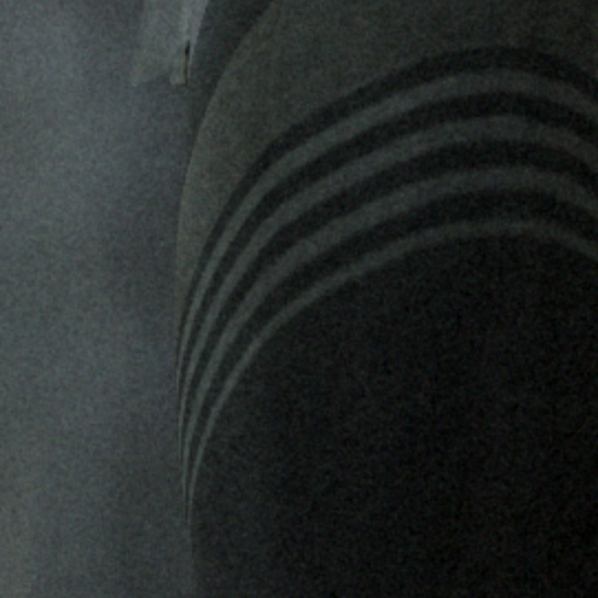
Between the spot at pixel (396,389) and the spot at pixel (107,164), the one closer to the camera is the spot at pixel (396,389).
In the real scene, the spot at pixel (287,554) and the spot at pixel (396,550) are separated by 2.2 centimeters, point to point.
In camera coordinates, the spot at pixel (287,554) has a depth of 16.7 centimeters.
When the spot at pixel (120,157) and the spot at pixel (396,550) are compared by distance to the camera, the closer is the spot at pixel (396,550).
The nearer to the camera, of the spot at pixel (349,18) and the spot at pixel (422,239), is the spot at pixel (422,239).
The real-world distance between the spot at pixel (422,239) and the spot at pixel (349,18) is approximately 4.2 centimeters.
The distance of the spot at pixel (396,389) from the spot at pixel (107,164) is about 98.4 centimeters.
